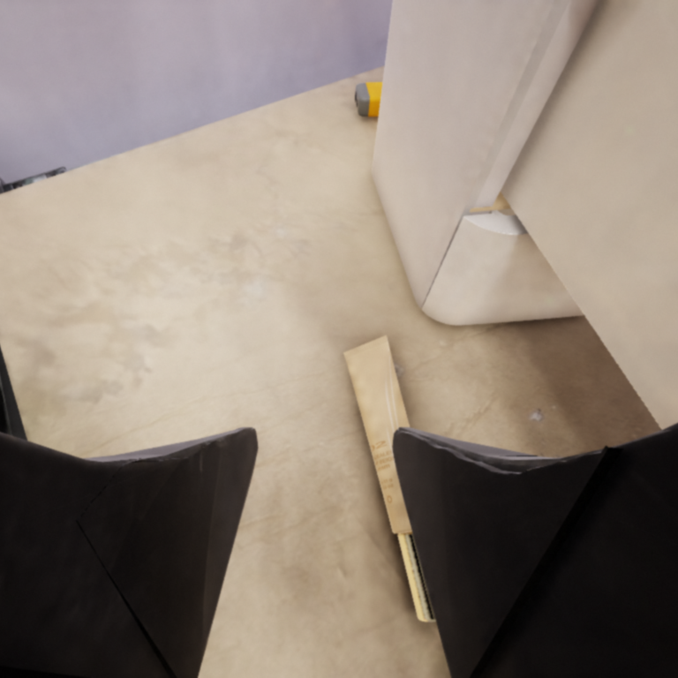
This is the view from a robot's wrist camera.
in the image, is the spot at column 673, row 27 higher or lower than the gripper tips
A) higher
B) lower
A) higher
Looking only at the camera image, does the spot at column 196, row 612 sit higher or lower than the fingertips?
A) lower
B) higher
A) lower
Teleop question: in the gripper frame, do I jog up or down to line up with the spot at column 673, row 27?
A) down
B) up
B) up
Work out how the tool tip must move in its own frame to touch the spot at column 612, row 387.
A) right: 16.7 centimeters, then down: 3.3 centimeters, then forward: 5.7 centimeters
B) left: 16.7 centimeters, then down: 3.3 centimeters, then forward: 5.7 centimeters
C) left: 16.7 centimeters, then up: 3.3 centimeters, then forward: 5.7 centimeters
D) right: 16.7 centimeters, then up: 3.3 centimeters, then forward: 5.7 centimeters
A) right: 16.7 centimeters, then down: 3.3 centimeters, then forward: 5.7 centimeters
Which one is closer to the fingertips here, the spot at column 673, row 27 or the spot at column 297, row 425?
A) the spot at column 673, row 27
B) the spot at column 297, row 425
B) the spot at column 297, row 425
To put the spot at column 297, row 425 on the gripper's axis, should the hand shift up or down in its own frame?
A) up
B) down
B) down
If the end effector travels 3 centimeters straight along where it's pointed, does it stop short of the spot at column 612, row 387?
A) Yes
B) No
A) Yes
